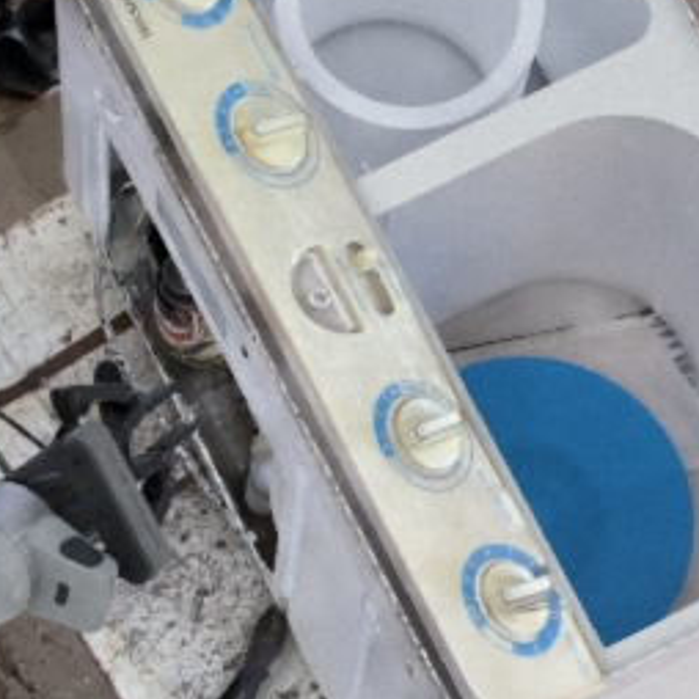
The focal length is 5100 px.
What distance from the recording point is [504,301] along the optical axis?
4.264m

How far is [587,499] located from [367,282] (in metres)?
0.536

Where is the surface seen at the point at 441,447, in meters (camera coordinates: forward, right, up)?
(3.695, 0.067, -0.071)

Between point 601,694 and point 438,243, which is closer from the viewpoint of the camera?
point 601,694

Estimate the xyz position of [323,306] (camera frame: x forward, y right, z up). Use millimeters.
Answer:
(3713, -19, 31)

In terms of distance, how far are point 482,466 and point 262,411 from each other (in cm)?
20.9

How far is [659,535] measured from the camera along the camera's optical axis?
422.0cm

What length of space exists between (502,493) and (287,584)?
1.810 feet

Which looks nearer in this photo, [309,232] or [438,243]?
[309,232]

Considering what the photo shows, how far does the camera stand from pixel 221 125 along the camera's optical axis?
146.57 inches

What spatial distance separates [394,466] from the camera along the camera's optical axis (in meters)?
3.669

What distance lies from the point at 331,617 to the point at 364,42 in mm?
511

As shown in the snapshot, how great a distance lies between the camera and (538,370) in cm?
425.0

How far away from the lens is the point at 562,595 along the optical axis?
3706 mm

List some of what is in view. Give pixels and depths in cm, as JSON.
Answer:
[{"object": "washing machine", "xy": [455, 254], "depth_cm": 403.9}, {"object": "black pliers", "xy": [268, 661], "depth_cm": 443.2}]

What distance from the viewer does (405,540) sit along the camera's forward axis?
3642mm

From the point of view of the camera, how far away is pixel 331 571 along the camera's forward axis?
3899 mm

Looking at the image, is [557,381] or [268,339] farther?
[557,381]
